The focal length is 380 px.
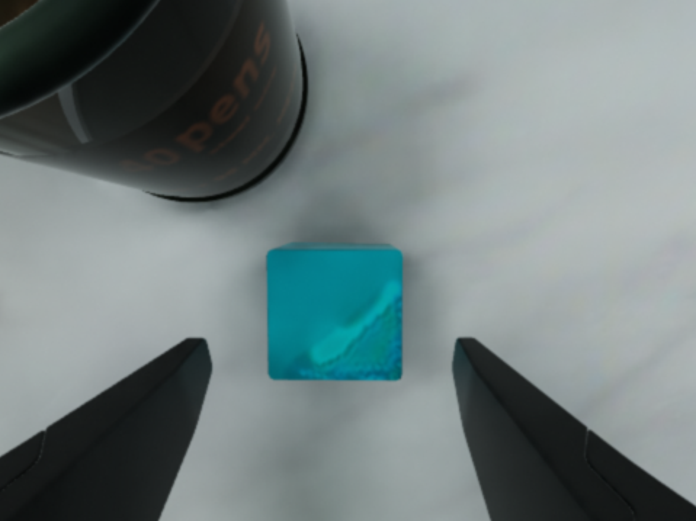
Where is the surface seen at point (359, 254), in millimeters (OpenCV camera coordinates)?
(4, -1, 106)

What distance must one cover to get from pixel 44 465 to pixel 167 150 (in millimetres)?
62

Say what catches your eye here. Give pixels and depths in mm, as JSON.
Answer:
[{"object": "teal cube", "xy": [314, 314], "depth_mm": 107}]

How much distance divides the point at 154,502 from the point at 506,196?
5.46 inches

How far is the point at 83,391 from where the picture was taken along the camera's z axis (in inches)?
5.90

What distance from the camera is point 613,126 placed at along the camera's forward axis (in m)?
0.141

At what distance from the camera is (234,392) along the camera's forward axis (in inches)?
5.83

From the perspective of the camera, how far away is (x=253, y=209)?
0.146 m

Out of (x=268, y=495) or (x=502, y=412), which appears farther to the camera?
(x=268, y=495)

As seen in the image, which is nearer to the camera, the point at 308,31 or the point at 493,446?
the point at 493,446

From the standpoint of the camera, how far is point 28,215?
0.149 m

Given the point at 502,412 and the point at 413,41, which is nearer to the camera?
the point at 502,412

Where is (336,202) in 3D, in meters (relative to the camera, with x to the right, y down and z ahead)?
(-0.004, -0.021, 0.145)

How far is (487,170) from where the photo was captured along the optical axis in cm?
14.3

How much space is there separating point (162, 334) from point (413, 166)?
11.5 cm

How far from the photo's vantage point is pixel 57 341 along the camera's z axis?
0.150 m

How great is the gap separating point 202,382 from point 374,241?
3.12 inches

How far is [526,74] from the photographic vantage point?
14.2 centimetres
